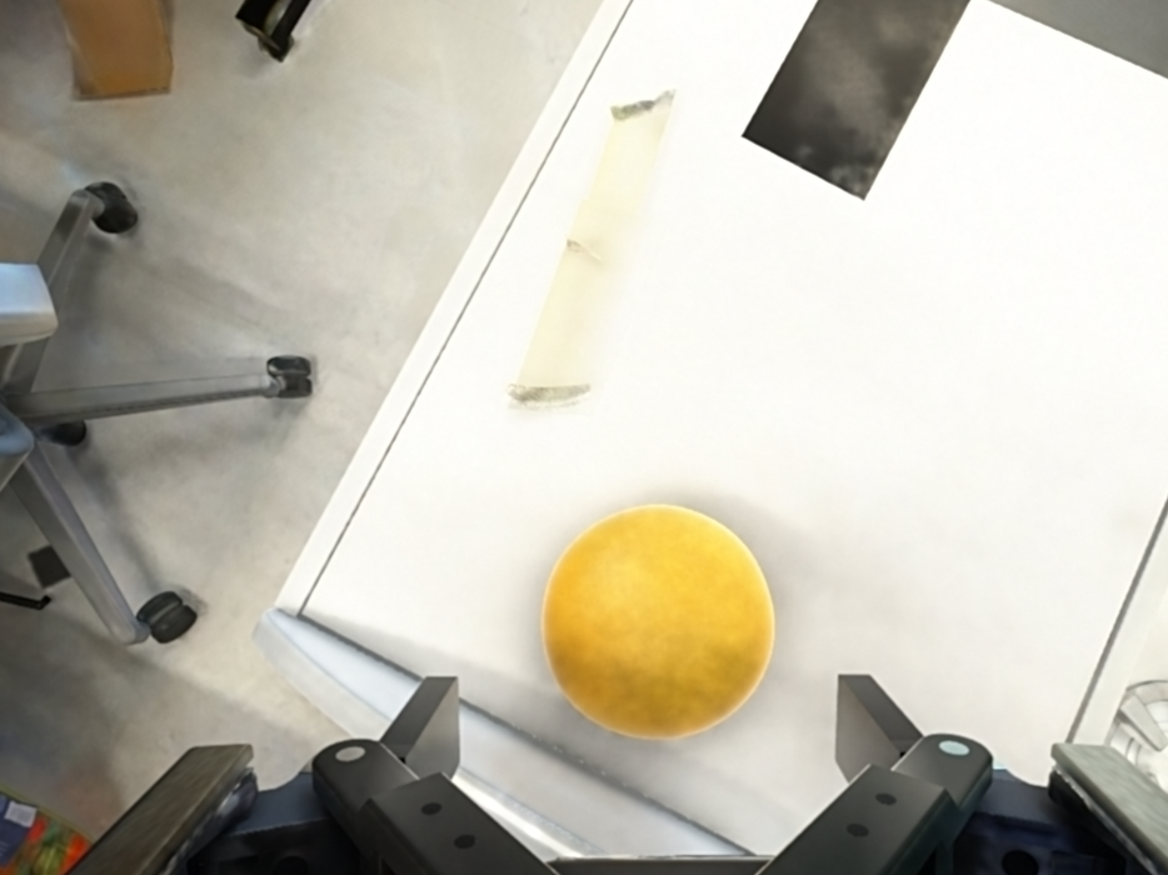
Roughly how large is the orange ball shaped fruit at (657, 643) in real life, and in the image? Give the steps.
True size ≈ 6.0 cm
Opposite edges: (657, 505), (657, 738)
Apparent size = 738 − 505 = 233 px
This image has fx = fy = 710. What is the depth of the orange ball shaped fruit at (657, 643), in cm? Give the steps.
Depth = focal length × true size / apparent size = 710 × 6.0 / 233 = 18.3 cm
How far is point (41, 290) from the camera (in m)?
0.656
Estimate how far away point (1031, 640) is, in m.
0.229
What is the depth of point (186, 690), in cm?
103.5
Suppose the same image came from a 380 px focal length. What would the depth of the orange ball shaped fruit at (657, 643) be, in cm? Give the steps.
Depth = focal length × true size / apparent size = 380 × 6.0 / 233 = 9.8 cm
